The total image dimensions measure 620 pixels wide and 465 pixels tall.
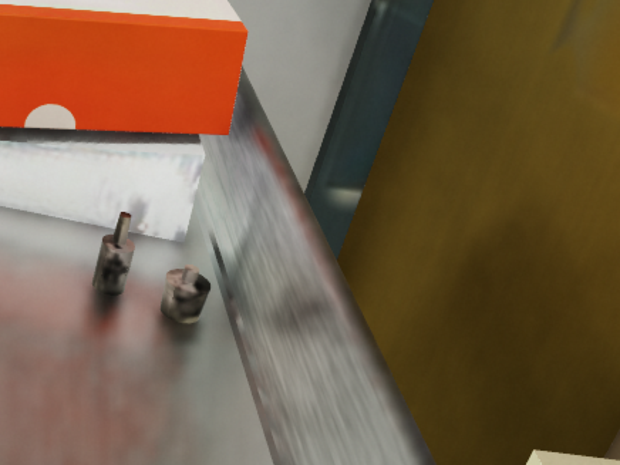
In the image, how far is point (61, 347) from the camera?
1.354 feet

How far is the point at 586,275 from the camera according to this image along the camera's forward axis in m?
1.343

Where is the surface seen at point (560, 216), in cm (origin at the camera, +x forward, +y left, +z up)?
(128.7, -28.8, 1.8)

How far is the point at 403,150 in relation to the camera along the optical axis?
3.886 ft

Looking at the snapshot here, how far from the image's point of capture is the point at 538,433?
146.4 cm

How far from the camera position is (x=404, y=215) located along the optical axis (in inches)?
48.37

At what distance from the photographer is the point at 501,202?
4.114ft

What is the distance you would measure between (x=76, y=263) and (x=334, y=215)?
619 mm

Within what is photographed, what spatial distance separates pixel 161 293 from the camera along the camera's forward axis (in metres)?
0.468

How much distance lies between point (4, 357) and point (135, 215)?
0.122 metres

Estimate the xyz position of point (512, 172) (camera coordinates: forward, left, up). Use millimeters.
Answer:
(1237, -224, 66)

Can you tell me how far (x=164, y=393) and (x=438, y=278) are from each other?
35.48 inches

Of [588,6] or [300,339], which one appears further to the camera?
[588,6]

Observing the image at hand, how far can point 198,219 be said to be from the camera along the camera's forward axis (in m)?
0.538

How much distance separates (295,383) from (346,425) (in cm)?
5.0

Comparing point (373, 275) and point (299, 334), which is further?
point (373, 275)

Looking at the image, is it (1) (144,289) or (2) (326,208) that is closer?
(1) (144,289)

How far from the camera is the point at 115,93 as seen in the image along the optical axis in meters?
0.479

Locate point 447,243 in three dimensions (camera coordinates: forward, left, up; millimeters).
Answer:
(1264, -155, -13)

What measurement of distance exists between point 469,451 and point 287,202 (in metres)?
1.077

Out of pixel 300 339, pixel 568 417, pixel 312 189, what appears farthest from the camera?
pixel 568 417

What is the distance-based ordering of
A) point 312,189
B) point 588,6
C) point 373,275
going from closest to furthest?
1. point 312,189
2. point 588,6
3. point 373,275

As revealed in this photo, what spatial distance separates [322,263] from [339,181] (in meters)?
0.665
